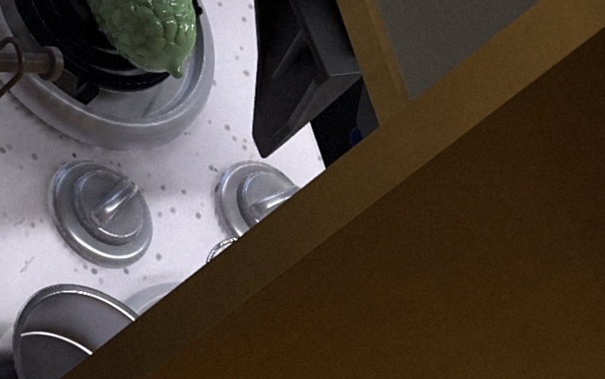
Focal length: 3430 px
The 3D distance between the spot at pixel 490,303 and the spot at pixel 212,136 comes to 1.5 ft.
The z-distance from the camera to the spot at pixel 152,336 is 3.6 ft.
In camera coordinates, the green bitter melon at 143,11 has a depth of 4.9 ft.
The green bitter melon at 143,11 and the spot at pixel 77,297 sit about 0.5 ft from each other.
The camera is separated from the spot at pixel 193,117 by 5.1 ft.
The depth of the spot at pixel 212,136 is 5.1 ft.
